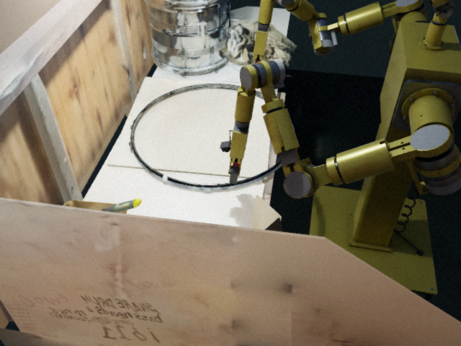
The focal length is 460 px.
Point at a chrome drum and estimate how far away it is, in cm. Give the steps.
Position in the image: (185, 60)
Edge pixels: (151, 51), (227, 42)
Size in the image = √((227 - 151)² + (51 - 42)²) = 77 px
True size ≈ 34.8 cm
Depth = focal length · true size / size in the image = 460 · 34.8 / 77 = 207.9 cm
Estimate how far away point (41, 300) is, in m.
1.016
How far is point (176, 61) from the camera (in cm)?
197.2
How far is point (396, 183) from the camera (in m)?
1.649
